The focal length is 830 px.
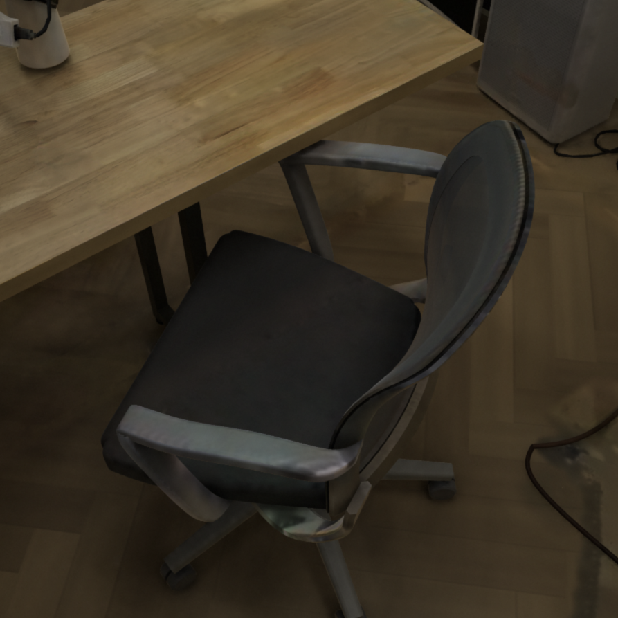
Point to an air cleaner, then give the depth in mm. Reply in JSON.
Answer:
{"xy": [587, 40], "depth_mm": 2048}

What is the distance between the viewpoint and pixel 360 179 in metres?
2.221

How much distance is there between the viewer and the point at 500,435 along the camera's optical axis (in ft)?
5.633

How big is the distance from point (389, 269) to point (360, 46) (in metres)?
0.696

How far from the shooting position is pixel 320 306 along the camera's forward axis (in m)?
1.355

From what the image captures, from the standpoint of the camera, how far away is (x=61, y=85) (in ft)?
4.448

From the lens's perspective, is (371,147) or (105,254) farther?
(105,254)

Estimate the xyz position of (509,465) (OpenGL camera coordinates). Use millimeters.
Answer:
(406, -318, -1672)

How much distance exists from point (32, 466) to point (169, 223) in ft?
2.383

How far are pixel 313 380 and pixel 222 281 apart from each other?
25.3 centimetres

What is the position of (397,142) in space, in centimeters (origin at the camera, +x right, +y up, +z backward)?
(24.4, 45.9, -231.7)

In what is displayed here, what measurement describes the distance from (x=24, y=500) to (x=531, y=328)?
115.4 cm

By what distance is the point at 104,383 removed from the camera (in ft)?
5.926

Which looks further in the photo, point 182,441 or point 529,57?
point 529,57

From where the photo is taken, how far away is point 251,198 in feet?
7.137

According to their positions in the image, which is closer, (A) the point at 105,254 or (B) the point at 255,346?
(B) the point at 255,346

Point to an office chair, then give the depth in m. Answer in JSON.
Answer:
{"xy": [286, 367], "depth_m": 1.278}

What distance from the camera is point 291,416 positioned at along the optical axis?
1.220 m

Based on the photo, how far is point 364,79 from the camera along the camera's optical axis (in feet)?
4.465
